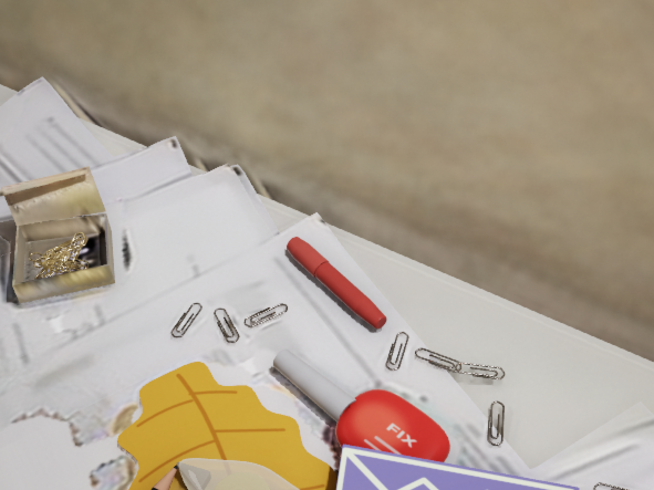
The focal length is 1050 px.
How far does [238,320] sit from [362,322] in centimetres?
6.0

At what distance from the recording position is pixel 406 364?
1.601 feet

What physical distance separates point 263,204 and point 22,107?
164 mm

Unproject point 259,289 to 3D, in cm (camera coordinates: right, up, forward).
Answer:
(-3.4, -2.2, 52.3)

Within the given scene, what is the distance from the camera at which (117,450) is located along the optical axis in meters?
0.464

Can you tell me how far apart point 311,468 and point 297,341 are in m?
0.070

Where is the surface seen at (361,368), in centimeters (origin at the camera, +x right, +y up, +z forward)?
(1.6, -5.8, 48.8)

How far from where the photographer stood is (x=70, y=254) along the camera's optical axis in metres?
0.537

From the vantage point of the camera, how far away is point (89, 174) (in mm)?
534

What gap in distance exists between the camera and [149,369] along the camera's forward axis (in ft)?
1.617

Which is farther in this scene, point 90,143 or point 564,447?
point 90,143

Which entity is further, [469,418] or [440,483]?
[469,418]

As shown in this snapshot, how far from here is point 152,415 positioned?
47.3 cm

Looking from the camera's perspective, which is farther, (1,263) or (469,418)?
(1,263)

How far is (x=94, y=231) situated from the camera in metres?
0.550

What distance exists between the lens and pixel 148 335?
506mm

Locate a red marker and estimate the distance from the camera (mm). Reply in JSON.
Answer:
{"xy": [355, 303], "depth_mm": 502}

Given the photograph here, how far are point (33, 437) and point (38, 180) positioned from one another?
133mm
